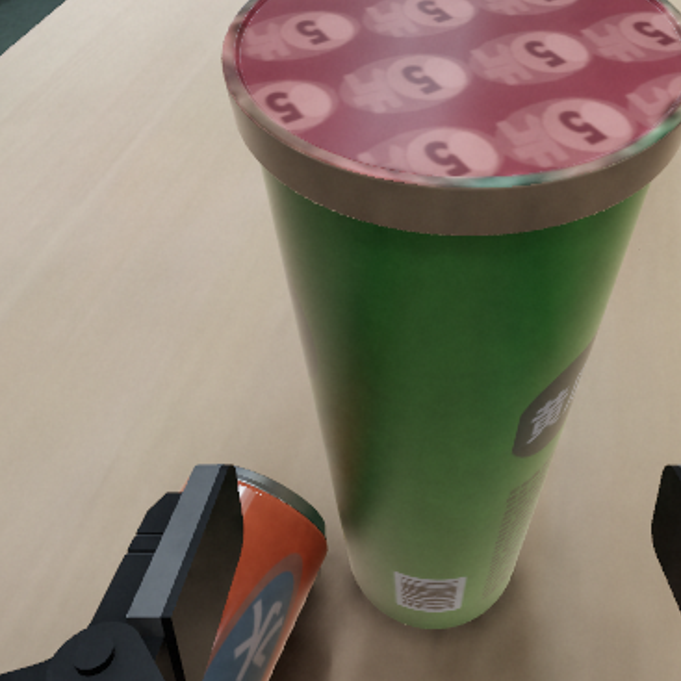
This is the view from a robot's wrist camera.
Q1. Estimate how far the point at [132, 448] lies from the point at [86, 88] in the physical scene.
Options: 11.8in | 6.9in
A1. 11.8in

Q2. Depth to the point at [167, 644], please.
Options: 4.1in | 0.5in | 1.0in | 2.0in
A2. 4.1in

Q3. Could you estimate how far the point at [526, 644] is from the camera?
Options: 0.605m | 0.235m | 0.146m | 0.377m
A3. 0.235m

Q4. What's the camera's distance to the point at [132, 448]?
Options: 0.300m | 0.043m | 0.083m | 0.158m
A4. 0.300m

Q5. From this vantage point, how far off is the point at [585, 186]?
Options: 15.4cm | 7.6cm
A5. 7.6cm

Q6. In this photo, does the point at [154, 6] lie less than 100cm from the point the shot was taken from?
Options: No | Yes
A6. Yes

